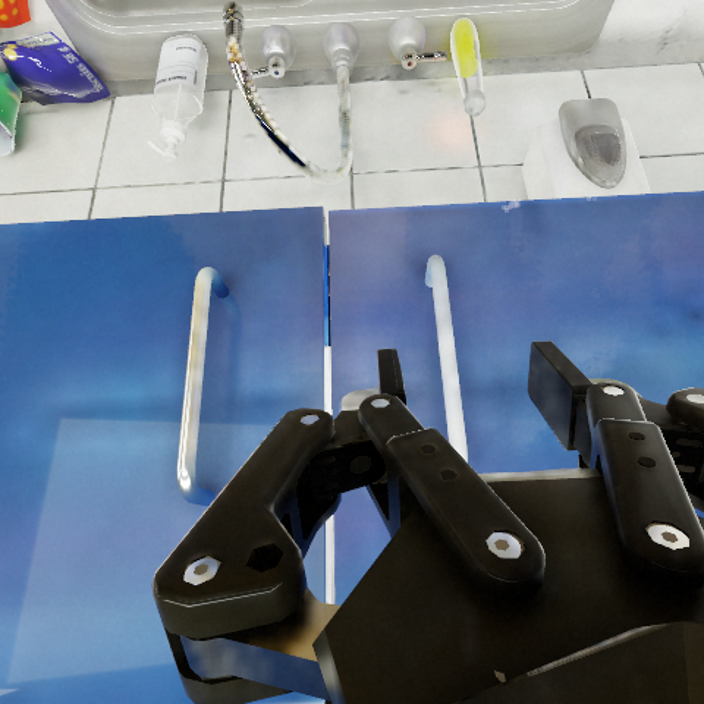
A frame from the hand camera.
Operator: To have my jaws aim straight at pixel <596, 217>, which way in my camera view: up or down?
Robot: Up.
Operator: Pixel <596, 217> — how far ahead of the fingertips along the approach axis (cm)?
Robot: 10.6 cm.
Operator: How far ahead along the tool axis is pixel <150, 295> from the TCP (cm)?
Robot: 8.3 cm.
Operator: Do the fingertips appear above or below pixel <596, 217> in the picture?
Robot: Below.
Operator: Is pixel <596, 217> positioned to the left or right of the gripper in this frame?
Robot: Right.
